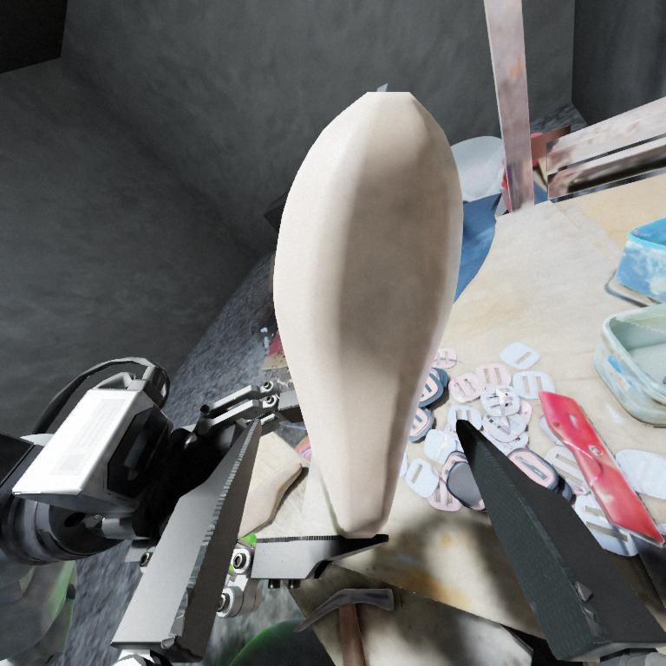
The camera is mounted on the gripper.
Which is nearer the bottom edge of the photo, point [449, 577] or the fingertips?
point [449, 577]

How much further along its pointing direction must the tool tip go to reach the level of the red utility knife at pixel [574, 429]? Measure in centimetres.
approx. 10.5 cm

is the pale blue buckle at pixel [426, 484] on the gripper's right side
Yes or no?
yes

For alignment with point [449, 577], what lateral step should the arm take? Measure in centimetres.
right by 11.9 cm

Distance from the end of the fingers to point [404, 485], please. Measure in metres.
approx. 0.317 m

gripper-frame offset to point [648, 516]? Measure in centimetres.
right by 26.9 cm / down by 16.6 cm / forward by 2.8 cm

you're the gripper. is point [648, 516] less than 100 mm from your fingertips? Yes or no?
no

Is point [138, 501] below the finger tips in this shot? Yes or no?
yes

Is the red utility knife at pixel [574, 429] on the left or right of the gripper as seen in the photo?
right

